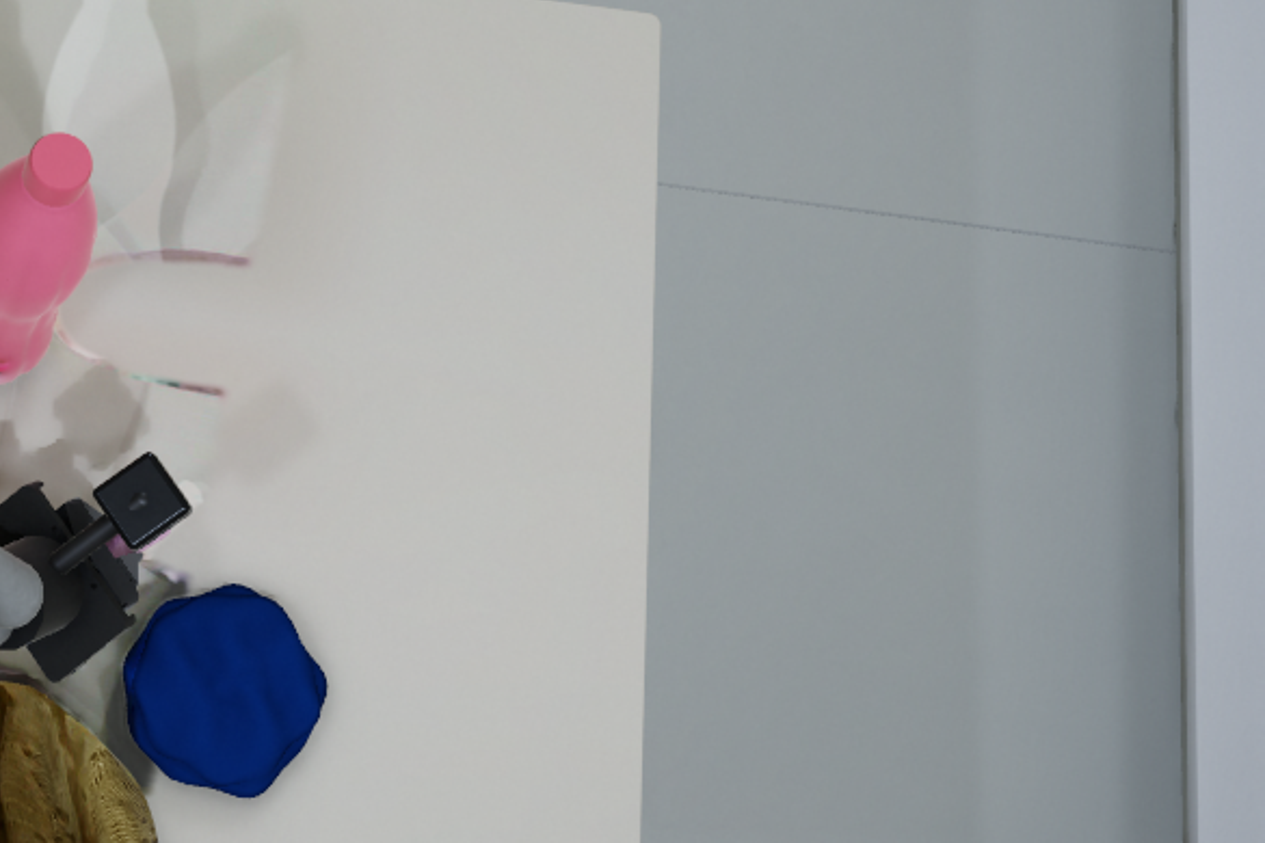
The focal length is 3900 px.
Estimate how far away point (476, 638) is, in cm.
242.0
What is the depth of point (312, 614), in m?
2.400
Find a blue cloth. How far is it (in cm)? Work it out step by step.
Position in the image: (187, 703)
Edges: (155, 764), (286, 614)
Size in the image = sqrt((286 - 155)**2 + (764 - 614)**2) = 199 px
Actual size ~ 12.0 cm
Distance = focal length * actual size / size in the image = 3900 * 12.0 / 199 = 235.2 cm
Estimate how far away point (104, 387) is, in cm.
241.8
